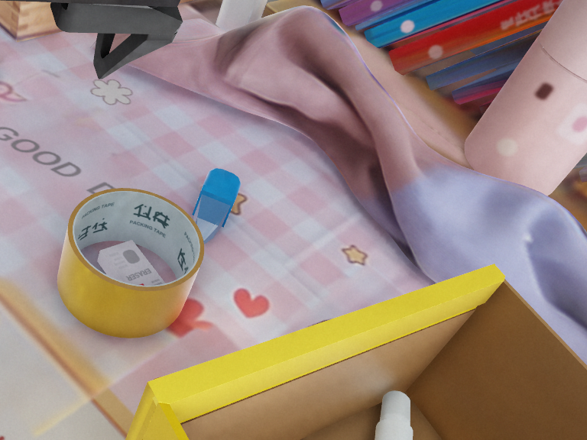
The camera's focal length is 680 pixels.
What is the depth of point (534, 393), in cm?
36.1
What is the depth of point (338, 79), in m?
0.56
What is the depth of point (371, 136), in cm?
55.5
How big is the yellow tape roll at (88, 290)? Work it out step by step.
True size: about 9.4 cm
Edge pixels: (98, 332), (154, 193)
Size in the image = sqrt((154 - 98)^2 + (332 - 193)^2) = 150 px
